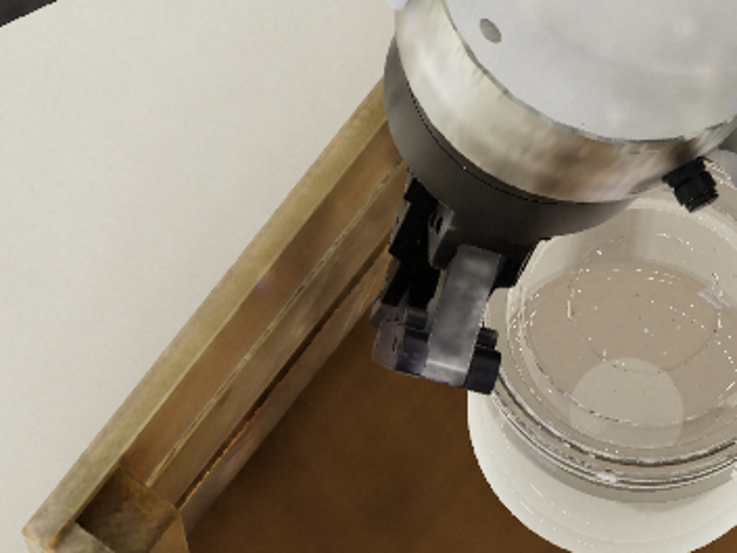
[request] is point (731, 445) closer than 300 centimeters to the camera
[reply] yep
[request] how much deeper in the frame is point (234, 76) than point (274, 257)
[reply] 16.6 centimeters
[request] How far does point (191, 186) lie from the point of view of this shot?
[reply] 122.9 centimeters
